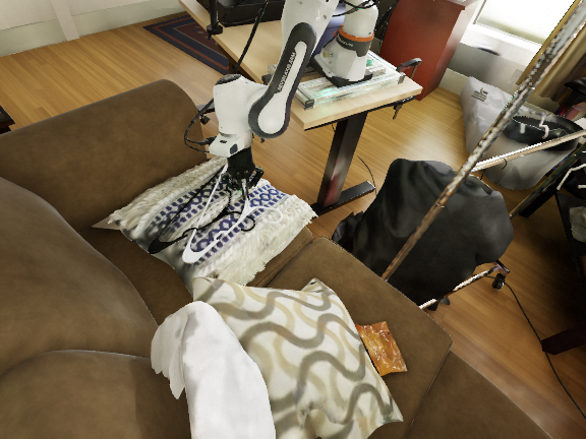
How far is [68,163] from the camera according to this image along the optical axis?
95.9 centimetres

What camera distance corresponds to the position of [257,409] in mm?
532

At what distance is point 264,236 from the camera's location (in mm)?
940

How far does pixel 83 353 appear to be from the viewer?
0.525 m

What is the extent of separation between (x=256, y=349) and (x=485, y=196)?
0.763 metres

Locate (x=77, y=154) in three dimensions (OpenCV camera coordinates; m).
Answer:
(-0.673, -0.201, 0.971)

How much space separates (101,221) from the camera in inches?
43.34

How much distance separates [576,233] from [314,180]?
1378 mm

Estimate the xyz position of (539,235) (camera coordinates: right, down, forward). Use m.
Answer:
(1.446, 0.093, 1.884)

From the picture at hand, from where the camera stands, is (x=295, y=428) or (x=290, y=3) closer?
(x=295, y=428)

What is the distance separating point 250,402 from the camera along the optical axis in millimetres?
532

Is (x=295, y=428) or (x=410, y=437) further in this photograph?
(x=410, y=437)

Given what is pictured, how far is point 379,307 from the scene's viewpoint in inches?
38.03

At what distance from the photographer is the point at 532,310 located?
157.5cm

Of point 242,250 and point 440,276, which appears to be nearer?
point 242,250

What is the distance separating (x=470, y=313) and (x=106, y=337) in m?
1.541

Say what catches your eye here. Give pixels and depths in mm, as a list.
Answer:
- white coat hanger (186, 257): 839 mm
- black coat hanger (154, 246): 864 mm
- orange snack bag (381, 356): 851 mm
- silver clothes rack (540, 73): 591 mm
- white cloth (240, 391): 530 mm

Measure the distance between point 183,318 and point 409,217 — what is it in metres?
0.788
